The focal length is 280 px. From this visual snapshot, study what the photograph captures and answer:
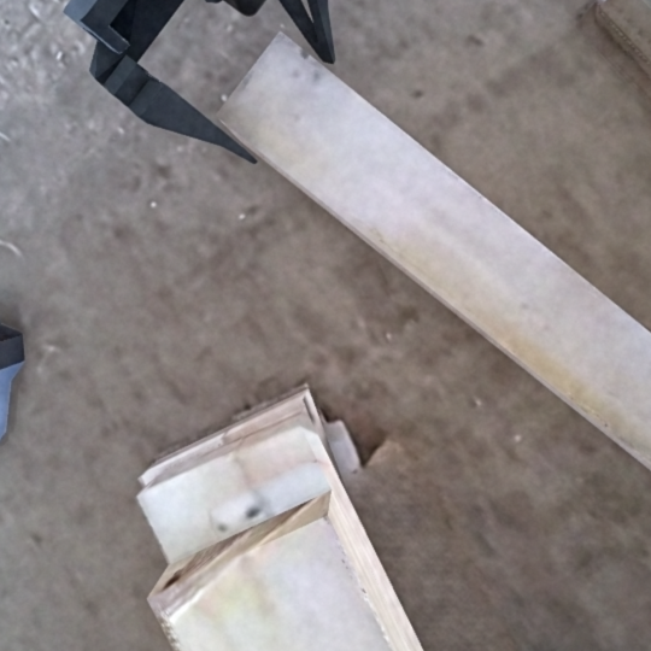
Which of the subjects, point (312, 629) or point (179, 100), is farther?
point (312, 629)

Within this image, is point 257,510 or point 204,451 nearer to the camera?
point 257,510

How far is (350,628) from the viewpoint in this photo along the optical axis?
0.237m

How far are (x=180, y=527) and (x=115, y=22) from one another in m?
0.327

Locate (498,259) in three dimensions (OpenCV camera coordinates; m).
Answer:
(0.129, -0.053, 0.178)

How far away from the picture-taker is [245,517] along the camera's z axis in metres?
0.256

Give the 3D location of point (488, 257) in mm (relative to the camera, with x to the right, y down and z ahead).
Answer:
(122, -55, 179)

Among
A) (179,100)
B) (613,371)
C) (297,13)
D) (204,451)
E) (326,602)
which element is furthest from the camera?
(204,451)

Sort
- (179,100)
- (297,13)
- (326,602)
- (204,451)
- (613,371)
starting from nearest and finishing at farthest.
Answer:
1. (179,100)
2. (297,13)
3. (613,371)
4. (326,602)
5. (204,451)

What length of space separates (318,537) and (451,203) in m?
0.248

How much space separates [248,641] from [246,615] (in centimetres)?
1.9

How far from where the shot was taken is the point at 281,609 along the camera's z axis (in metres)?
0.241

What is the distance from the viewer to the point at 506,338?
19.1 centimetres

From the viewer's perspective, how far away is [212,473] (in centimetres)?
25.2

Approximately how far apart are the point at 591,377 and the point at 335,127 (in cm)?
26.2

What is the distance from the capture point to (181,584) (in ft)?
0.812

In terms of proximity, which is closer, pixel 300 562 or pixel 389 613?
pixel 300 562

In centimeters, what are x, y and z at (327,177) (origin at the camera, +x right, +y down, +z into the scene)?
(0.5, -11.3, 18.4)

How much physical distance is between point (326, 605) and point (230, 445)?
124 mm

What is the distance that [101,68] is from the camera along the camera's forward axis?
0.140 metres

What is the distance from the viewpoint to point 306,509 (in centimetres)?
23.8

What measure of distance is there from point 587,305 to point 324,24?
0.858 feet

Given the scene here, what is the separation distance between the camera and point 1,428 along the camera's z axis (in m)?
0.316
